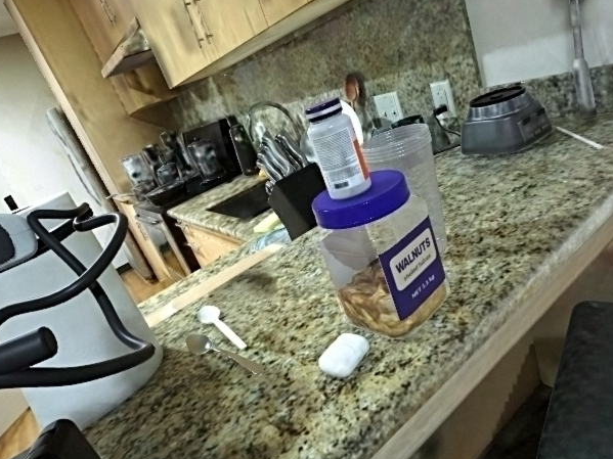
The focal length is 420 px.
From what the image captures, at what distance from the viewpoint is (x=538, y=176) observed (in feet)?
2.471

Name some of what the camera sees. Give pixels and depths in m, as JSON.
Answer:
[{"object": "clear jar", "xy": [381, 279], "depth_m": 0.451}, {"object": "bottle", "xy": [342, 177], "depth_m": 0.451}, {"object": "grey long handled utensil", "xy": [581, 70], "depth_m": 0.893}, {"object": "white spoon", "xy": [206, 317], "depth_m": 0.711}, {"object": "metal utensil", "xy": [200, 347], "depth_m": 0.630}]

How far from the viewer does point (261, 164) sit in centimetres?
111.3

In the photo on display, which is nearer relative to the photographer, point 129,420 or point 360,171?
point 360,171

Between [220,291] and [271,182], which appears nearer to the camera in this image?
[220,291]

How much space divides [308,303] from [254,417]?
211mm

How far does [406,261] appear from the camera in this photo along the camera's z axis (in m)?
0.461

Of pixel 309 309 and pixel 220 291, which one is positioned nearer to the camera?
pixel 309 309

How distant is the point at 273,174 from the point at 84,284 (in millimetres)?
974

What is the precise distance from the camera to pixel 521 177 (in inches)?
30.55

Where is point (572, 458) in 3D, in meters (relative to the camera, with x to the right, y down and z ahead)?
(0.417, 0.359, 0.649)

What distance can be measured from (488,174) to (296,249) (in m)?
0.423

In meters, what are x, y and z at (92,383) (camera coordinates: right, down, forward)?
(-0.281, 0.203, 0.556)

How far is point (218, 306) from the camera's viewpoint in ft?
2.439

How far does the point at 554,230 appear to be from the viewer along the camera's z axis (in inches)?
22.75

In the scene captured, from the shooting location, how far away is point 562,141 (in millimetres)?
864

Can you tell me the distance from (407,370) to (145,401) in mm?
353

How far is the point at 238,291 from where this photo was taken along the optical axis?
76.7cm
